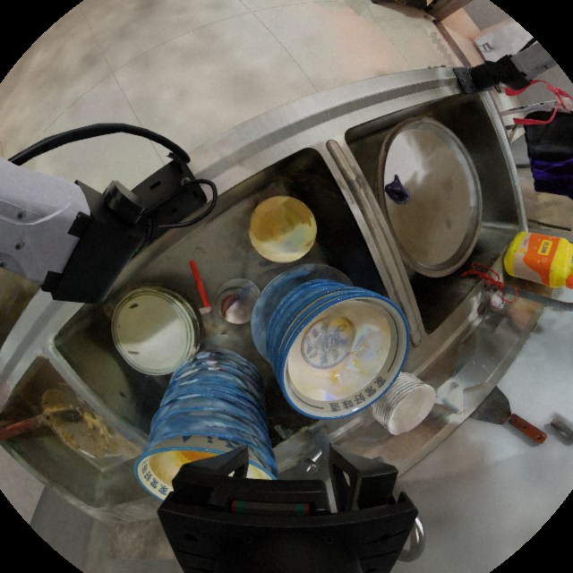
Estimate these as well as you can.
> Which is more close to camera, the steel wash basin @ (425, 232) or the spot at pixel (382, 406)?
The spot at pixel (382, 406)
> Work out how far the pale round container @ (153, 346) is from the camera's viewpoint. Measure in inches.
About 17.1 inches
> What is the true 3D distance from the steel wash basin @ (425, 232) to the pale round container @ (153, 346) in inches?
About 25.8 inches
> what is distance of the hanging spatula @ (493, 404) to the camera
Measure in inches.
About 12.0 inches
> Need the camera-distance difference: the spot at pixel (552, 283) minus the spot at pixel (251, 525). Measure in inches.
About 10.3 inches
